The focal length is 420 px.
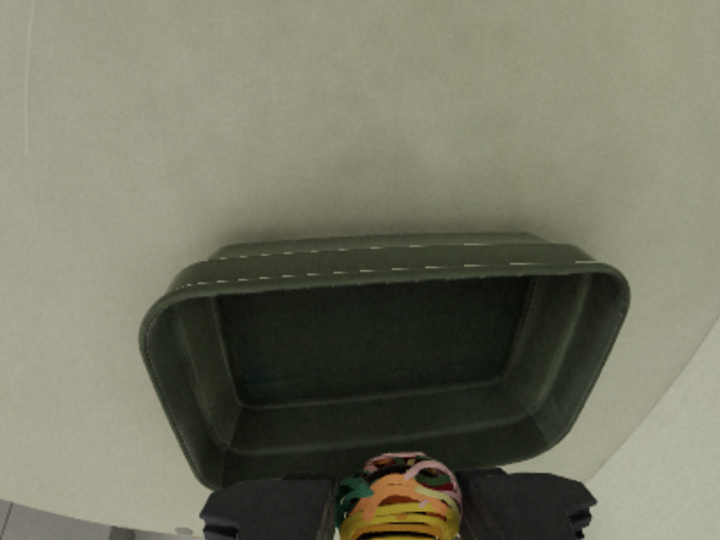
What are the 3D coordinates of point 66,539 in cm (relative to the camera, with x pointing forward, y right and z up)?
(100.9, -108.2, -94.3)

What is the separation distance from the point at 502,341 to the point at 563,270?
0.085m

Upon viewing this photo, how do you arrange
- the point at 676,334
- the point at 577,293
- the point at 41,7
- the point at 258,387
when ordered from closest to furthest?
the point at 41,7
the point at 577,293
the point at 258,387
the point at 676,334

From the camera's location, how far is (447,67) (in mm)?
132

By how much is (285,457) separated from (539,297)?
13.7 cm

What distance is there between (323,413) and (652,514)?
287 mm

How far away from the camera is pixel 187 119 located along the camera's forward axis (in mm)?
127

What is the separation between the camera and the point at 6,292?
0.462 feet

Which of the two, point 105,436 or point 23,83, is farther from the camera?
point 105,436

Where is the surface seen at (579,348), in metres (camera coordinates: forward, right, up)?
(0.160, 0.095, -0.032)

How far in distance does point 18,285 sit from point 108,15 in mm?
119

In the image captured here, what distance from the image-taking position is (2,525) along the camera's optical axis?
92.2 cm

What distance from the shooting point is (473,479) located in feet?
0.320

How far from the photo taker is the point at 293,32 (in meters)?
0.119

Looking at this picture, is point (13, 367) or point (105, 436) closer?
point (13, 367)

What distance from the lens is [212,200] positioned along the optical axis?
0.143 meters

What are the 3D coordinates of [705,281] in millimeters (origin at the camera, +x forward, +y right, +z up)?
(208, 227, 0)

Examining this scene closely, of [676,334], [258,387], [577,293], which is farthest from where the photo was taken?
[676,334]

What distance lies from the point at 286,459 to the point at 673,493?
296 mm

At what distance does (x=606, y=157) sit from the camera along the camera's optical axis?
15.7 cm

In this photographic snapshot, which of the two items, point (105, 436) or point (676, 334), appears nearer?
point (105, 436)

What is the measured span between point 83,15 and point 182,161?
67mm

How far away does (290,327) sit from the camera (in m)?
0.172
